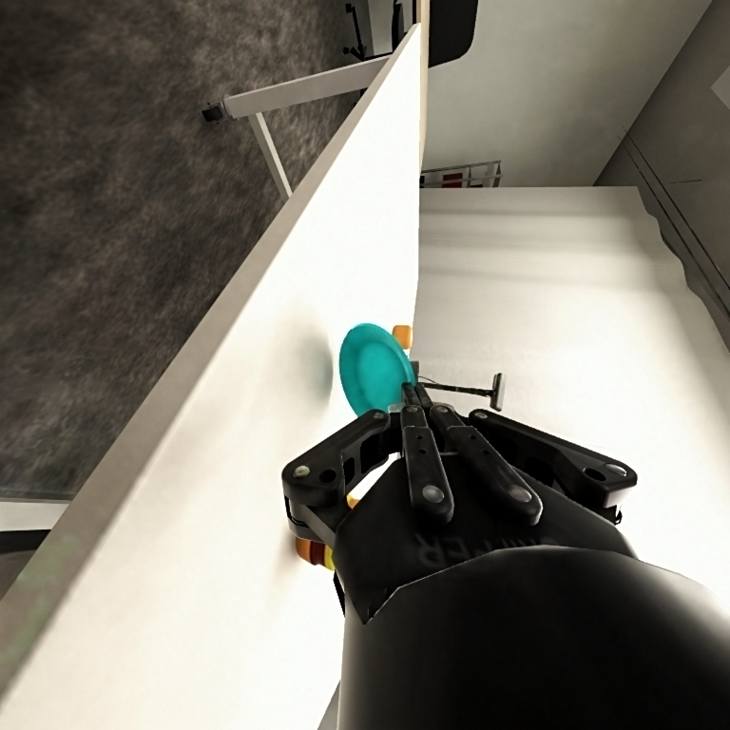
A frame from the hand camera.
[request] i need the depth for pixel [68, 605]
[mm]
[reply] 64 millimeters
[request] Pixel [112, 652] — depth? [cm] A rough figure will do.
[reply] 7 centimeters
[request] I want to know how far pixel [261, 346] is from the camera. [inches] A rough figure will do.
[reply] 5 inches
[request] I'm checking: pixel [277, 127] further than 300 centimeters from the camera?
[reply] no
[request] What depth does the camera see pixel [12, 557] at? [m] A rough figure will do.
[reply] 0.55 meters
